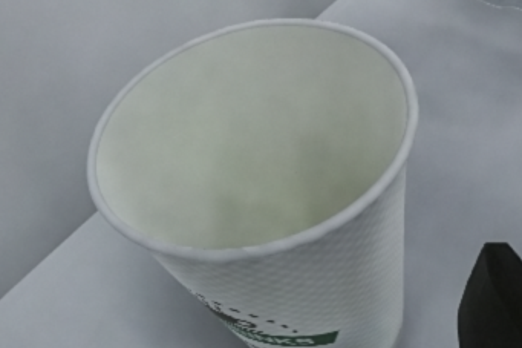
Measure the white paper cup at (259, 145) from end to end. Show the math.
Physical size ~ 9.6 cm
Endpoints: (159, 58), (402, 270)
Apparent size = sqrt((402 - 159)**2 + (270 - 58)**2) = 322 px
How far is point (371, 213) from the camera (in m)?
0.131
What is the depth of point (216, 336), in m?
0.243
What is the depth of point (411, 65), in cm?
32.6
